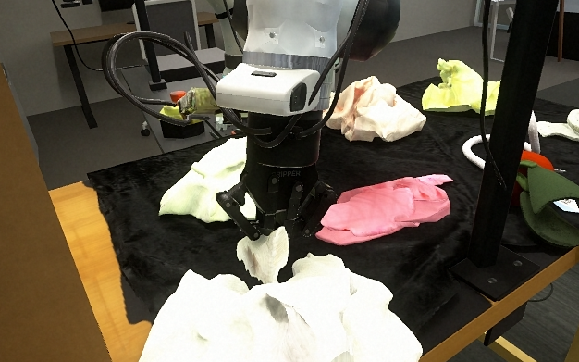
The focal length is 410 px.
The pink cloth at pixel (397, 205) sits 22.2 inches from the camera.
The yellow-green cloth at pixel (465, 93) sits 34.3 inches from the camera.
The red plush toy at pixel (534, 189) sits 19.7 inches from the camera.
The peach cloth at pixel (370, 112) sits 30.0 inches from the camera.
